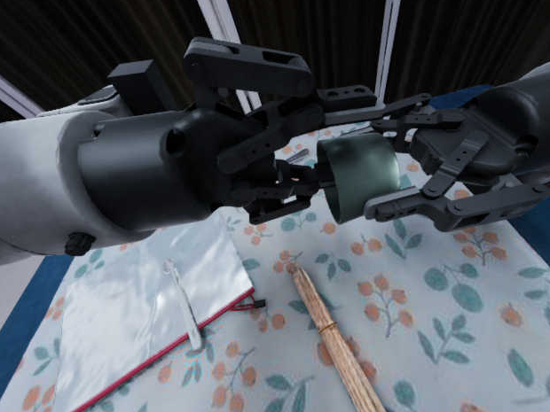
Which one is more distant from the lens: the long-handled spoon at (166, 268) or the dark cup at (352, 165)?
Looks like the long-handled spoon.
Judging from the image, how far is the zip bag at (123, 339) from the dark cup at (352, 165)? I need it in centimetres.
44.2 cm
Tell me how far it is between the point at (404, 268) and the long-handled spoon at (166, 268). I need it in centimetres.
Looks like 42.0 cm.
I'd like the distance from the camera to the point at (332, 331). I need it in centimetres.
Looks like 25.7 cm.
